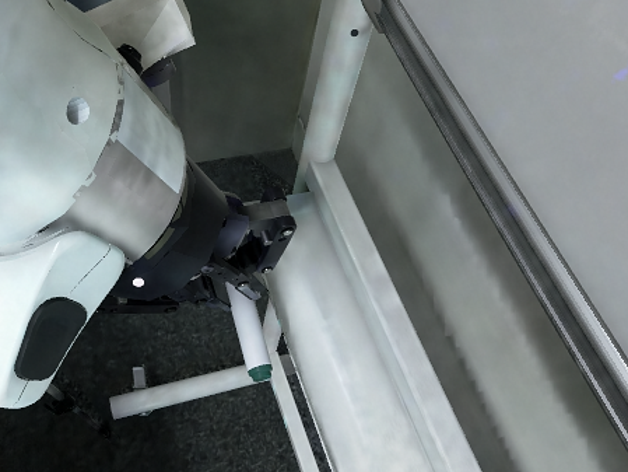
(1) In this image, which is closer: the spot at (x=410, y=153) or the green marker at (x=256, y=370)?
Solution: The green marker at (x=256, y=370).
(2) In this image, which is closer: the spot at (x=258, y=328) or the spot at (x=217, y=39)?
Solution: The spot at (x=258, y=328).
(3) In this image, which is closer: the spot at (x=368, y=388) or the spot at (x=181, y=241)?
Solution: The spot at (x=181, y=241).
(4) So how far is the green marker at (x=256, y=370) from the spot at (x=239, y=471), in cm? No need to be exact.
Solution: 73 cm.
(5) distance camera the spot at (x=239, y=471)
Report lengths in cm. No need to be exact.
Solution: 99 cm.
